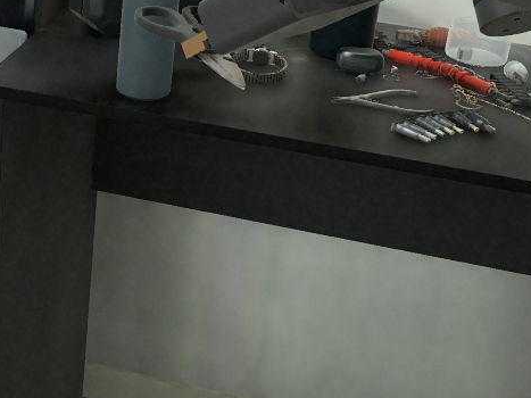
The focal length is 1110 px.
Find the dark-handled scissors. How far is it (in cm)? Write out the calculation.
Location: (181, 28)
Endpoints: (137, 24), (199, 24)
Apparent size = 199 - 137 = 62 px
Real size ≈ 5.6 cm
Distance from the camera = focal length × real size / apparent size = 1110 × 5.6 / 62 = 100.3 cm
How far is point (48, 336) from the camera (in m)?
1.65
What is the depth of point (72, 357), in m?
1.82
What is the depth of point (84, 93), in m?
1.24
